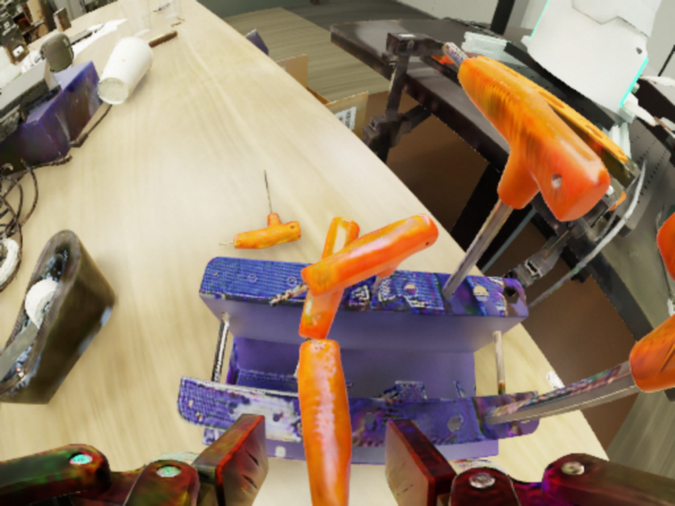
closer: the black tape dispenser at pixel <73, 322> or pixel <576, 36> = black tape dispenser at pixel <73, 322>
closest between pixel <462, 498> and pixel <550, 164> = pixel <462, 498>
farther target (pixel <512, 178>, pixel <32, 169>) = pixel <32, 169>
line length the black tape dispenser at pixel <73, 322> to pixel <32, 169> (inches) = 13
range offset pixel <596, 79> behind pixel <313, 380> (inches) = 5
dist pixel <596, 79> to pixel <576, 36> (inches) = 2
